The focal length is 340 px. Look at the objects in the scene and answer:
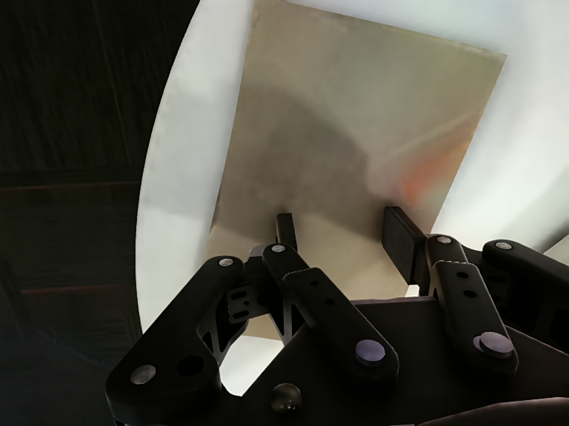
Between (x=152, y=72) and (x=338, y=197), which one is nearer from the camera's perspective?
(x=338, y=197)

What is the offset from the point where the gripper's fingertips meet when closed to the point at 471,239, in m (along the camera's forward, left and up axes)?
(0.005, -0.071, -0.007)

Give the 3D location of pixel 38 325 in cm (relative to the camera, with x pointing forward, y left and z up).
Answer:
(107.2, 76.9, -35.4)

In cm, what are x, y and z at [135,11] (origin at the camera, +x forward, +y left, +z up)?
(75.9, 32.9, 44.7)

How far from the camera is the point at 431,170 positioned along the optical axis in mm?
160

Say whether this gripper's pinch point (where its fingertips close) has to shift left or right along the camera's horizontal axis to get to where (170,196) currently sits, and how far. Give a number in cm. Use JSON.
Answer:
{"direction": "left", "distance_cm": 8.0}

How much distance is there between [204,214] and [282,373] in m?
0.105

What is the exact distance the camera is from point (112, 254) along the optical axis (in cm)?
98.8

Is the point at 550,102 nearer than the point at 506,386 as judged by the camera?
No

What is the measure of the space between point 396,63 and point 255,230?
96 mm

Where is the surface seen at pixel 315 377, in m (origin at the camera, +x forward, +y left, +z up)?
(0.074, -0.007, -0.036)

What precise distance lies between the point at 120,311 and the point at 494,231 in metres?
1.125

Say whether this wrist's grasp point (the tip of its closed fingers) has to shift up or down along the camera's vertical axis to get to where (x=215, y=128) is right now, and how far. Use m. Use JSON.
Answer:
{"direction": "up", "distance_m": 0.044}

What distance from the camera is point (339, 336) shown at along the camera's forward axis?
7.6 cm

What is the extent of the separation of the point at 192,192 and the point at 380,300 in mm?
102

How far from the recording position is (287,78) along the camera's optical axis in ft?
0.466

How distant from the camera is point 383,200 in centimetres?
16.5

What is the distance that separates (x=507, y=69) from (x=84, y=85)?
90.8 cm

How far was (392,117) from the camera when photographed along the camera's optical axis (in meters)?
0.150

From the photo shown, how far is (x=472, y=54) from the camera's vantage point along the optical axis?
14.0 centimetres

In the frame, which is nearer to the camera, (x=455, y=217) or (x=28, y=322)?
(x=455, y=217)

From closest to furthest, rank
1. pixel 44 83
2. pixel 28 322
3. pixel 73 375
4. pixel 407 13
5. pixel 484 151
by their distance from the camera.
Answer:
pixel 407 13 → pixel 484 151 → pixel 44 83 → pixel 28 322 → pixel 73 375

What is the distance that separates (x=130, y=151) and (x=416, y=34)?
0.869 metres

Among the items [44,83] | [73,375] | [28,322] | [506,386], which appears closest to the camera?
[506,386]

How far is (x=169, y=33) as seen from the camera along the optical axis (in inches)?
30.65

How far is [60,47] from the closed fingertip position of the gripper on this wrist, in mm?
896

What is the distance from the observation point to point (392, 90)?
146mm
